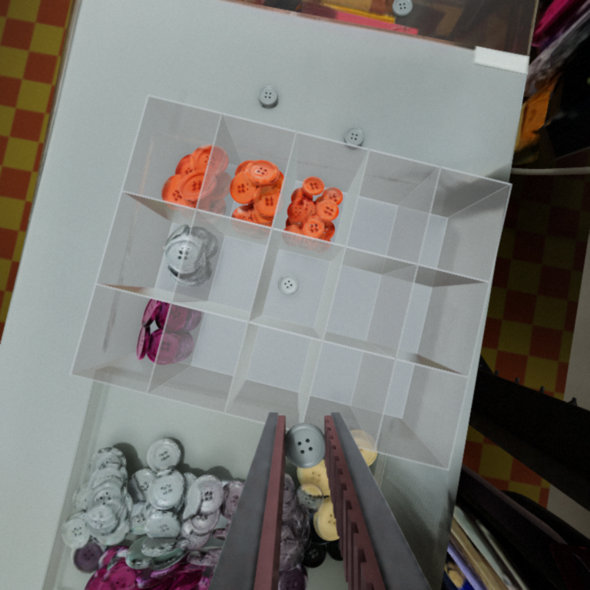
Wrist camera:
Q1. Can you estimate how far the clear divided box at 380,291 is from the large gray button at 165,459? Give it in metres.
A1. Between the large gray button at 165,459 and the clear divided box at 380,291, the distance is 0.224 metres.

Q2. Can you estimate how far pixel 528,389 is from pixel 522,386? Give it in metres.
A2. Between pixel 522,386 and pixel 528,389, the distance is 0.013 metres.

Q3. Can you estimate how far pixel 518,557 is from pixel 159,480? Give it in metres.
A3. Between pixel 159,480 and pixel 518,557, the distance is 1.220 metres.

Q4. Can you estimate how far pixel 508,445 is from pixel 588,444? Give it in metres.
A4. Between pixel 588,444 and pixel 508,445, the distance is 0.153 metres.

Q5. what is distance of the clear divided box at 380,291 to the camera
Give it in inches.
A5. From the viewpoint of this photo, the clear divided box at 380,291 is 5.7 inches away.

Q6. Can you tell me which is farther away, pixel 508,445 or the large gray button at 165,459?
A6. Seen from the camera, of pixel 508,445 and the large gray button at 165,459 the further one is pixel 508,445.

